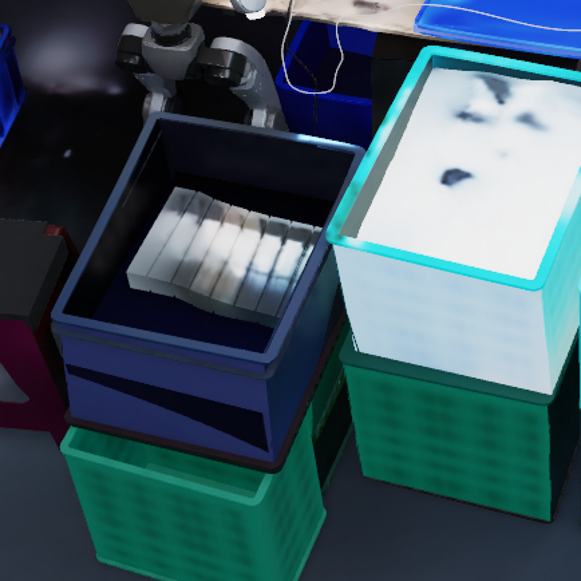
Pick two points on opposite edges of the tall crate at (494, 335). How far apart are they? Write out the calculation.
True size ~ 70.3 cm
Edges: (436, 369), (504, 57)
Size in pixels = sqrt((504 - 436)**2 + (369 - 57)**2) = 319 px
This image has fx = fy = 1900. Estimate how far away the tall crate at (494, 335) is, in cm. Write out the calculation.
Distance from the camera = focal length * true size / size in pixels = 1900 * 70.3 / 319 = 418.7 cm
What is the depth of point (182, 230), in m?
4.120
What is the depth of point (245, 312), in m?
3.956
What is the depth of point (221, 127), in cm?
416.3
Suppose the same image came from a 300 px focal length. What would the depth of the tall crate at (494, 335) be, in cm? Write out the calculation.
Distance from the camera = focal length * true size / size in pixels = 300 * 70.3 / 319 = 66.1 cm
